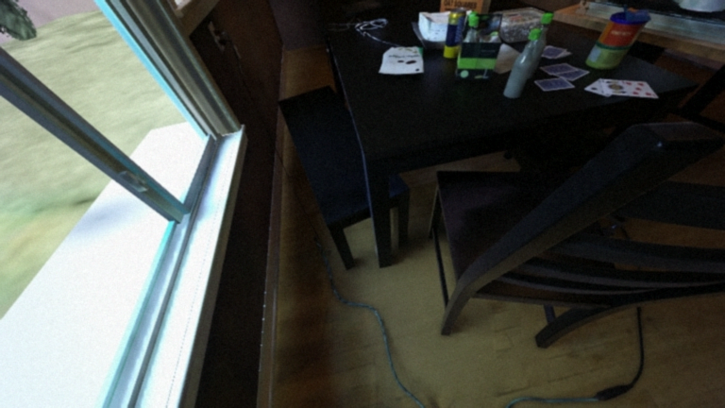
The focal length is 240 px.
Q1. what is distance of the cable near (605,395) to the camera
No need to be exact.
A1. 0.81 metres

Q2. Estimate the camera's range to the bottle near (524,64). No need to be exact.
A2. 0.64 metres

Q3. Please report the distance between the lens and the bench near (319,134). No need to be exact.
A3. 1.24 metres

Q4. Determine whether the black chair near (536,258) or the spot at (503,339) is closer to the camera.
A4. the black chair near (536,258)

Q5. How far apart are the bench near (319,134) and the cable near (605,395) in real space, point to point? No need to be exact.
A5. 1.52 metres

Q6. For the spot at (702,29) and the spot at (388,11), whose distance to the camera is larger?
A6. the spot at (388,11)

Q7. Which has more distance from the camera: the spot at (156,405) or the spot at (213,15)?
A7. the spot at (213,15)

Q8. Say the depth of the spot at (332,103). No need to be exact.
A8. 1.42 metres

